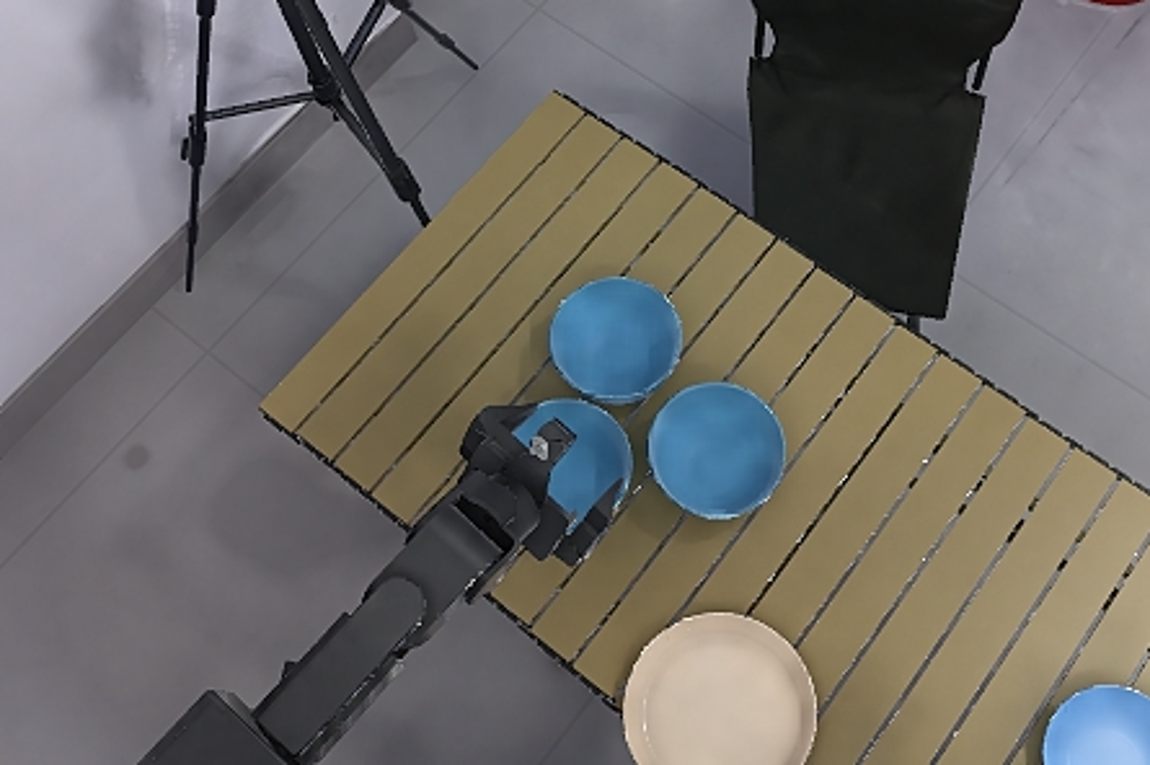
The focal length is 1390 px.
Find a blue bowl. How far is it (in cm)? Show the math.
Pixel: (735, 458)
Opposite edges: (646, 450), (784, 450)
Size in the image = 784 - 646 = 138 px
Physical size ≈ 14.0 cm
Distance from the camera = focal length · physical size / size in the image = 1390 · 14.0 / 138 = 141.0 cm
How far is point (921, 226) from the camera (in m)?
1.764
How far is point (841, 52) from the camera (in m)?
1.842
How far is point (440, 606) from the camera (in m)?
1.070
